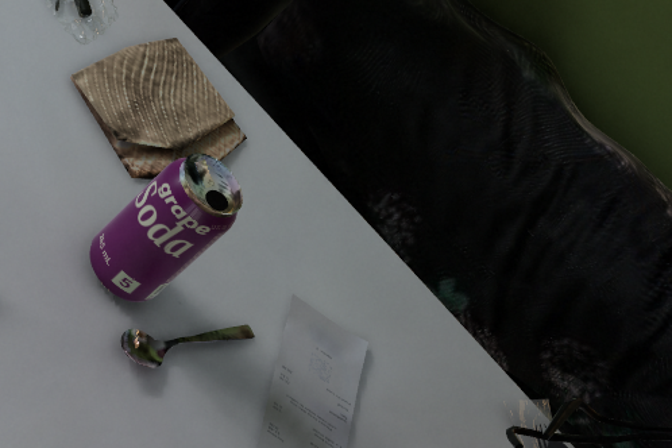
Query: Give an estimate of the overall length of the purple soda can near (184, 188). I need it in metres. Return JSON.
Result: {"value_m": 0.13}
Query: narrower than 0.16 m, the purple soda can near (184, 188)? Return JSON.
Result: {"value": true}
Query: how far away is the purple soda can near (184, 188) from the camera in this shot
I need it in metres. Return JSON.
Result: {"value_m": 1.38}
